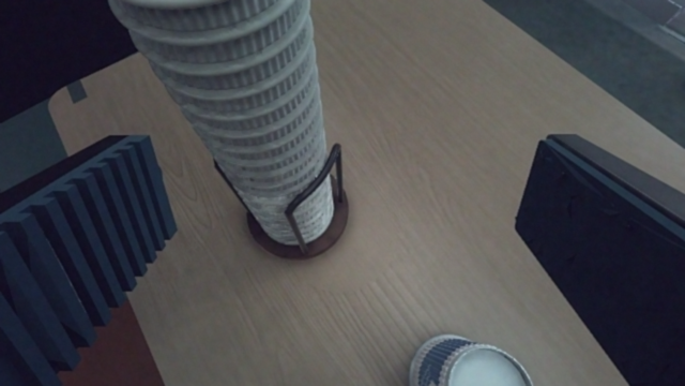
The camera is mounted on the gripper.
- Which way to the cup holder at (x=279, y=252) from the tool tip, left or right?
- Left.
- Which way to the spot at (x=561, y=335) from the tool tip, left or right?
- Right.
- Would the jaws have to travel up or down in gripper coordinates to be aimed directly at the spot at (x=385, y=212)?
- Down.
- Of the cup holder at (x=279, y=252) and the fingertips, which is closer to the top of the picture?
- The fingertips.
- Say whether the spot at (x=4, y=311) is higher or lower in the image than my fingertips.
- Lower.
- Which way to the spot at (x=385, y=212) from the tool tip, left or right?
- Right.
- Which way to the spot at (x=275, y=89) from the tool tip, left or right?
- Left.
